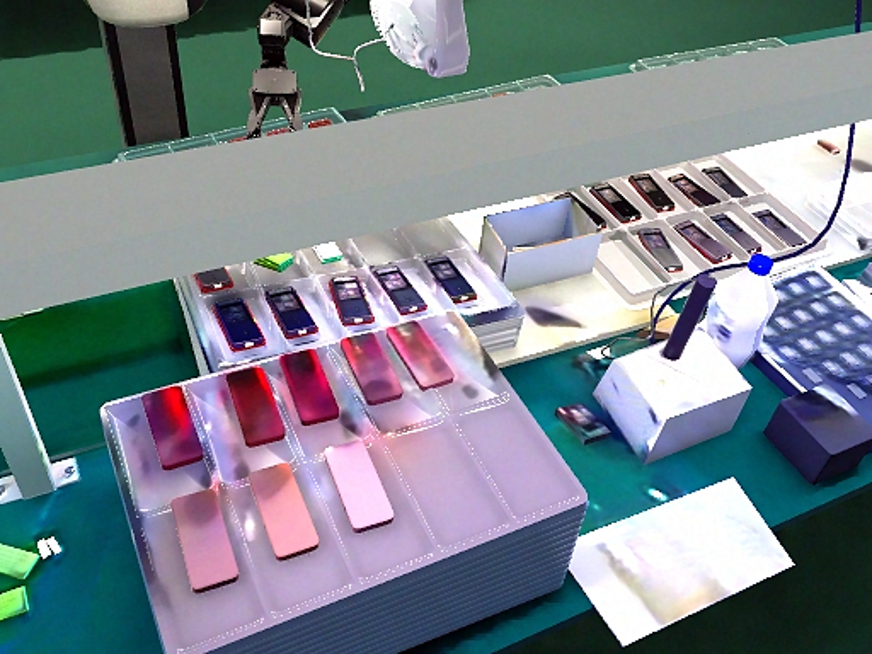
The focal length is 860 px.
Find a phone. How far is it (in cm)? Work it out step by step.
Position in the image: (198, 508)
Edges: (182, 547), (227, 534)
Apparent span = √((227 − 182)² + (547 − 534)²) = 47 px
Real span ≈ 4.8 cm
Depth = focal length × real span / apparent span = 860 × 4.8 / 47 = 87.8 cm
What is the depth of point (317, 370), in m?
1.10
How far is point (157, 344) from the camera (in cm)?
136.0
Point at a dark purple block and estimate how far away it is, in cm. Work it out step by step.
Position in the image: (831, 430)
Edges: (784, 398), (854, 468)
Apparent span = √((854 − 784)² + (468 − 398)²) = 99 px
Real span ≈ 15.0 cm
Depth = focal length × real span / apparent span = 860 × 15.0 / 99 = 130.3 cm
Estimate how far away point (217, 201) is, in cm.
53.3
